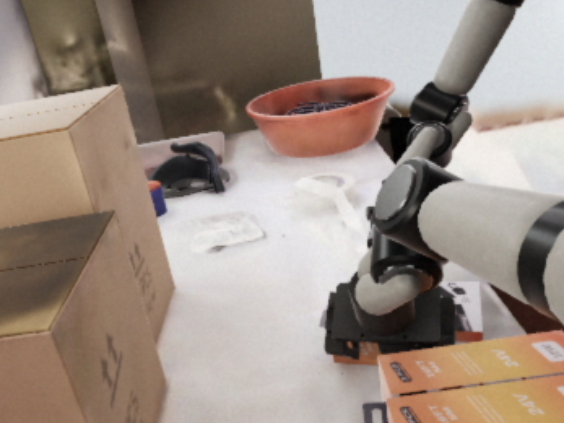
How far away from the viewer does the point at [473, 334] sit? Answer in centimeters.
63.2 cm
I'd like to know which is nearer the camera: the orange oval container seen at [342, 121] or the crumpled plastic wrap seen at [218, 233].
The crumpled plastic wrap
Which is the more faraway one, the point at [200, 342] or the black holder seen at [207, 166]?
The black holder seen at [207, 166]
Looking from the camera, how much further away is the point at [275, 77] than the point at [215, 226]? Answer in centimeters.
120.9 cm
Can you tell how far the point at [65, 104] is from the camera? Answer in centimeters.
71.1 cm
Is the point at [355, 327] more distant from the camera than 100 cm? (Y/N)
N
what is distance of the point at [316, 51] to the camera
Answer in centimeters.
227.3 cm
